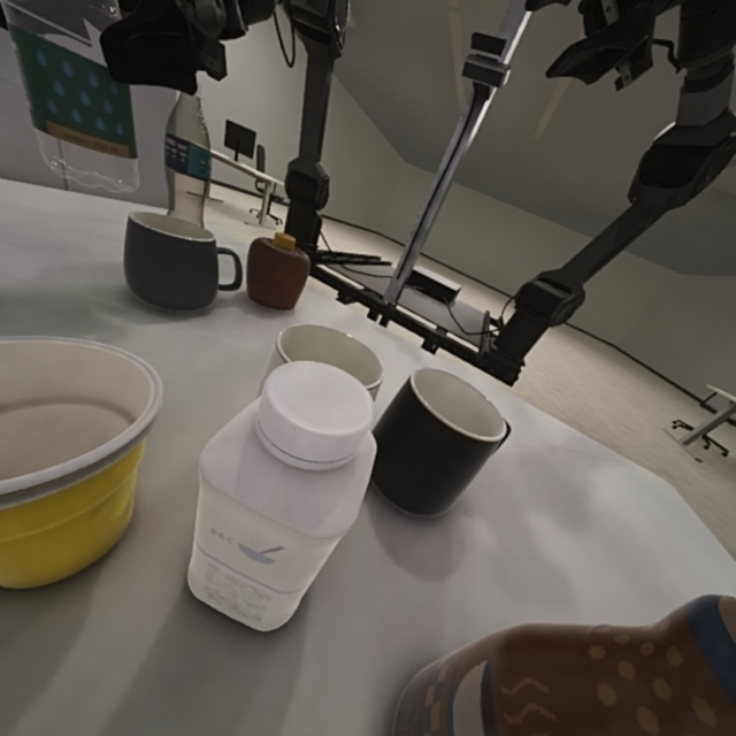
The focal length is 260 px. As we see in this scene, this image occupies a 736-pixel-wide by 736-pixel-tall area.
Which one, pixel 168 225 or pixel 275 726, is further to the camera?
pixel 168 225

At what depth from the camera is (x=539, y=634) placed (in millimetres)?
84

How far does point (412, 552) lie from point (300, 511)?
144 mm

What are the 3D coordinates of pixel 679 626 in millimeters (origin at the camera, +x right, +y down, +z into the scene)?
(70, 58, 59)

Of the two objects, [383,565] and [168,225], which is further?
[168,225]

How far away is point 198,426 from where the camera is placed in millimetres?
202

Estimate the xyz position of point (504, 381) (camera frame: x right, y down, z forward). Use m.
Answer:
(0.335, 0.033, 0.644)

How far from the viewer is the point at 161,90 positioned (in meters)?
0.58

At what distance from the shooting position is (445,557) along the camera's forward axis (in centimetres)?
19.1

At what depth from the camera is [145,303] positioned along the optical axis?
0.998 feet

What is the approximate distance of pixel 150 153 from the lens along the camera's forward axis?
61.2 cm

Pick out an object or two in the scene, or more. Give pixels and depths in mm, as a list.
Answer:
- red mug [271,280]: 381 mm
- white bottle [252,576]: 101 mm
- clear water bottle [58,62]: 171 mm
- soda bottle [191,179]: 435 mm
- dark blue mug [181,252]: 276 mm
- black cup [436,409]: 261 mm

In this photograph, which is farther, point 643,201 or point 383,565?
point 643,201

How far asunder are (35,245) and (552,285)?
0.80 m

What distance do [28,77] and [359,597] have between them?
1.295ft

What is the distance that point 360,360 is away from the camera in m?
0.23

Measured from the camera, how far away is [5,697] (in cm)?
9.1

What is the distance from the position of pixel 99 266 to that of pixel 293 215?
0.44 m
